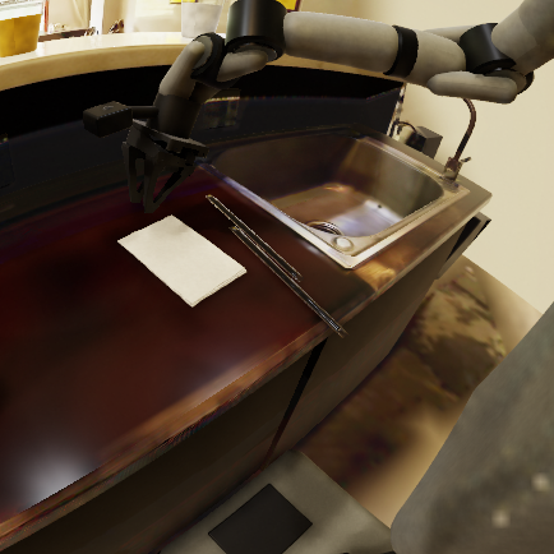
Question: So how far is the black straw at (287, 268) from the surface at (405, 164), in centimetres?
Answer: 63.1 cm

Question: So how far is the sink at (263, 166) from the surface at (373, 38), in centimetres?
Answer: 52.9 cm

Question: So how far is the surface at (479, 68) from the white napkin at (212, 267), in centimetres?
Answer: 38.7 cm

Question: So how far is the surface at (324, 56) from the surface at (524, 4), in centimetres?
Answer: 22.7 cm

